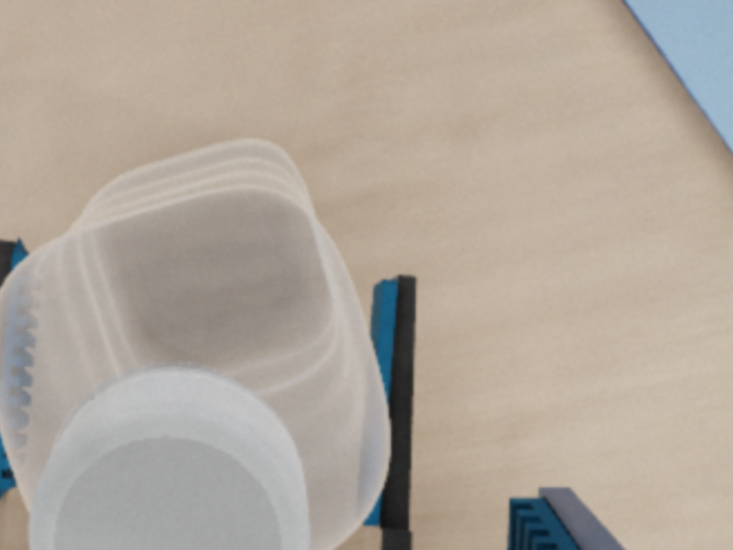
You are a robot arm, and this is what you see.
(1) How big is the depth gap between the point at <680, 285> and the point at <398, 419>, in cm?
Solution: Approx. 12.4cm
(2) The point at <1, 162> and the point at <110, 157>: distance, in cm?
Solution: Approx. 3.1cm
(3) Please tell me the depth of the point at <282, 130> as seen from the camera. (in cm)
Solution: Approx. 35.8cm
